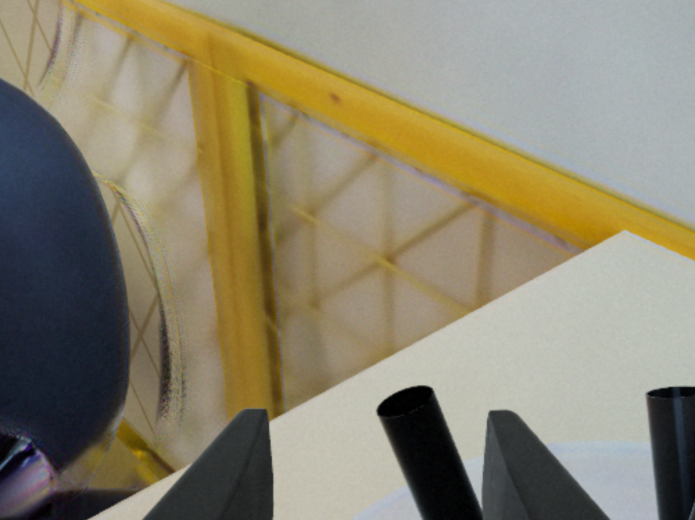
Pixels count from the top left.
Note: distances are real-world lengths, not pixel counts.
**Question:** Between pixel (25, 322) and pixel (9, 379), what's the distance?
**Answer:** 4.4 cm

**Question:** distance from camera to pixel (25, 322)?
**Answer:** 72.1 cm

**Question:** How far does pixel (267, 495) lie from the point of view of this shot?
**Answer:** 11.5 cm

**Question:** Distance from pixel (267, 495) to pixel (31, 344)?
**Answer:** 65.5 cm

**Question:** Now find how far pixel (31, 382) is from pixel (13, 305).
**Answer:** 6.7 cm

**Question:** Need depth of pixel (9, 379) from the camera.
**Answer:** 72.7 cm

**Question:** the depth at pixel (31, 382)?
**Answer:** 74.2 cm

**Question:** 35 cm — is pixel (31, 344) closer than that to the camera? Write 1 for yes and 0 for no.
**Answer:** 0

